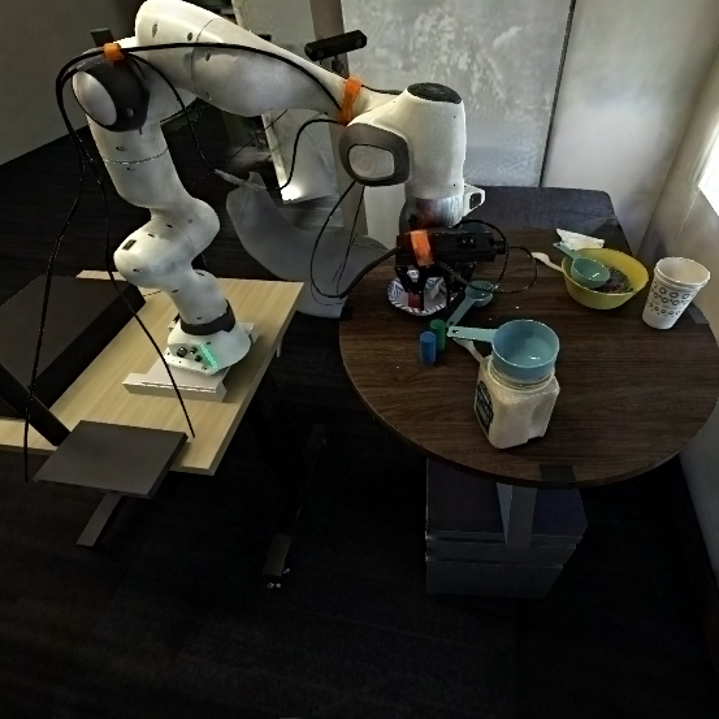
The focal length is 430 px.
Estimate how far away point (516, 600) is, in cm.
147.3
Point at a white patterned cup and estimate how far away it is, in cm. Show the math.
Pixel: (671, 286)
Edge pixels: (654, 278), (687, 304)
Span in the image = √((687 − 654)² + (304 − 278)²) = 42 px
Actual span ≈ 8.0 cm
Distance = focal length × actual span / span in the image = 430 × 8.0 / 42 = 81.9 cm
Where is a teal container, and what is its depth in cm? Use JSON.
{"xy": [515, 342], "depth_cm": 64.5}
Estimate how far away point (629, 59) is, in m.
1.793
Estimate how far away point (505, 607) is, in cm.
145.7
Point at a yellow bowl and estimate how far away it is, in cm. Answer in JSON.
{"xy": [600, 303], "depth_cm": 89.1}
